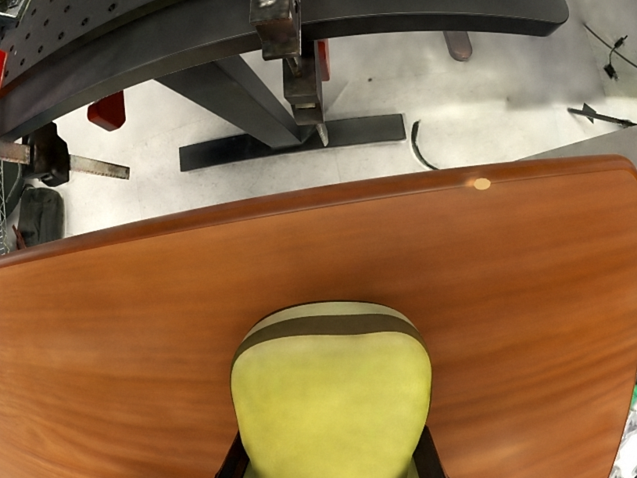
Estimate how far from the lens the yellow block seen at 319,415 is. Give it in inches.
2.3
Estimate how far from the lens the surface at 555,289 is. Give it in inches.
4.3
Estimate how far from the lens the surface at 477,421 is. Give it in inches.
4.6
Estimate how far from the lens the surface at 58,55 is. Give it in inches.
6.5
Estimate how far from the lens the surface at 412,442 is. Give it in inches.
2.4
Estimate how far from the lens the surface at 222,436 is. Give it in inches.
5.0
